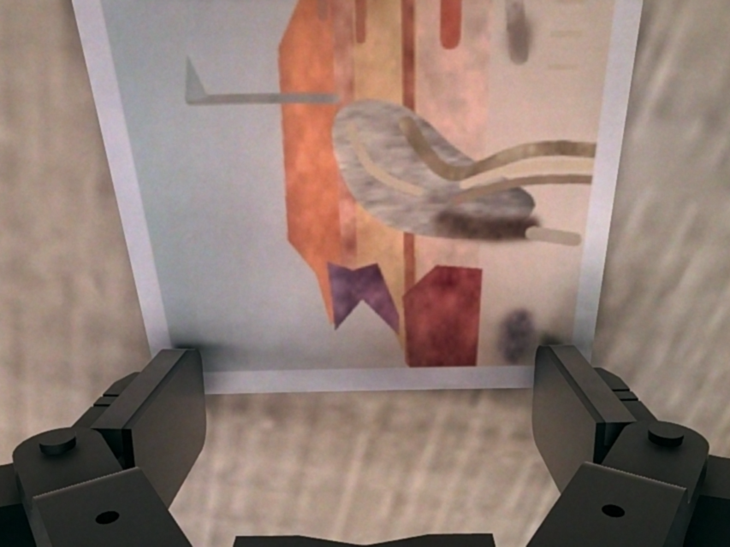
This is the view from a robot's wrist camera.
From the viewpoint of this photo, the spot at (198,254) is 14.1 cm away.
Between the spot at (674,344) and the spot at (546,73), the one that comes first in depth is the spot at (546,73).
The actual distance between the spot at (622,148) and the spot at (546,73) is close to 2.2 cm.
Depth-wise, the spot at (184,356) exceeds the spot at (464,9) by 2.4 cm.
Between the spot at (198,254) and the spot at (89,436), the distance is 4.3 cm.
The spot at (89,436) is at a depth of 11.0 cm.
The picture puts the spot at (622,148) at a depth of 13.3 cm.
